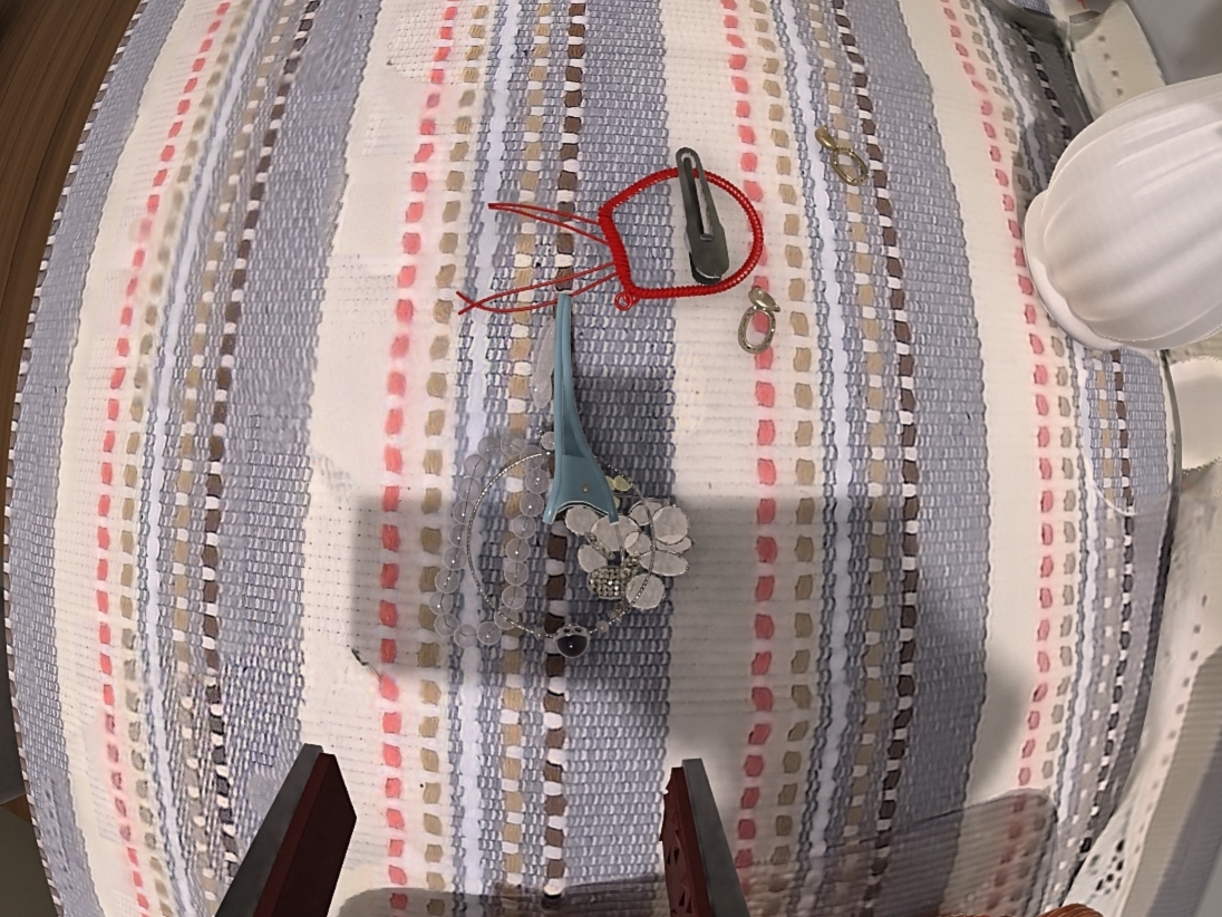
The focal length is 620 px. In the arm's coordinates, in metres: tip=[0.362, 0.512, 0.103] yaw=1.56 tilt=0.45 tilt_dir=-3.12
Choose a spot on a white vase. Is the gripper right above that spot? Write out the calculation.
White vase: pixel (1152, 229)
Where the gripper would land: (531, 679)
Error right in the picture ≈ 0.206 m
Error up in the picture ≈ 0.136 m
Picture right, in the arm's axes = (cos(yaw), sin(yaw)) = (cos(1.56), sin(1.56)) = (0.011, 1.000)
Picture up, in the arm's axes = (-sin(yaw), cos(yaw)) = (-1.000, 0.011)
Move = error right × picture right + error up × picture up = 0.206 × (0.011, 1.000) + 0.136 × (-1.000, 0.011) = (-0.134, 0.207) m
New position = tip + move = (0.362, 0.512) + (-0.134, 0.207) = (0.228, 0.719) m
Length of the move = √((-0.134)² + 0.207²) = 0.247 m
Lined up (within 0.02 m)? 0.247 ≥ 0.02, so no
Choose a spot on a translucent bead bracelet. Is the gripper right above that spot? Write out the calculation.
Translucent bead bracelet: pixel (471, 489)
Where the gripper would land: (531, 679)
Error right in the picture ≈ -0.019 m
Error up in the picture ≈ 0.062 m
Picture right, in the arm's axes = (cos(yaw), sin(yaw)) = (cos(1.56), sin(1.56)) = (0.011, 1.000)
Picture up, in the arm's axes = (-sin(yaw), cos(yaw)) = (-1.000, 0.011)
Move = error right × picture right + error up × picture up = -0.019 × (0.011, 1.000) + 0.062 × (-1.000, 0.011) = (-0.062, -0.018) m
New position = tip + move = (0.362, 0.512) + (-0.062, -0.018) = (0.300, 0.494) m
Length of the move = √((-0.062)² + (-0.018)²) = 0.065 m
Lined up (within 0.02 m)? 0.065 ≥ 0.02, so no
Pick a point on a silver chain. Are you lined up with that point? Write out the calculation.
Silver chain: pixel (579, 637)
Where the gripper would land: (531, 679)
Error right in the picture ≈ 0.015 m
Error up in the picture ≈ 0.017 m
Picture right, in the arm's axes = (cos(yaw), sin(yaw)) = (cos(1.56), sin(1.56)) = (0.011, 1.000)
Picture up, in the arm's axes = (-sin(yaw), cos(yaw)) = (-1.000, 0.011)
Move = error right × picture right + error up × picture up = 0.015 × (0.011, 1.000) + 0.017 × (-1.000, 0.011) = (-0.017, 0.015) m
New position = tip + move = (0.362, 0.512) + (-0.017, 0.015) = (0.345, 0.527) m
Length of the move = √((-0.017)² + 0.015²) = 0.023 m
Lined up (within 0.02 m)? 0.023 ≥ 0.02, so no
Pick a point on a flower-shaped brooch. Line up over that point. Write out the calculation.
Flower-shaped brooch: pixel (607, 533)
Where the gripper would land: (531, 679)
Error right in the picture ≈ 0.023 m
Error up in the picture ≈ 0.048 m
Picture right, in the arm's axes = (cos(yaw), sin(yaw)) = (cos(1.56), sin(1.56)) = (0.011, 1.000)
Picture up, in the arm's axes = (-sin(yaw), cos(yaw)) = (-1.000, 0.011)
Move = error right × picture right + error up × picture up = 0.023 × (0.011, 1.000) + 0.048 × (-1.000, 0.011) = (-0.048, 0.024) m
New position = tip + move = (0.362, 0.512) + (-0.048, 0.024) = (0.314, 0.536) m
Length of the move = √((-0.048)² + 0.024²) = 0.054 m
Lined up already (within 0.02 m)? 0.054 ≥ 0.02, so no
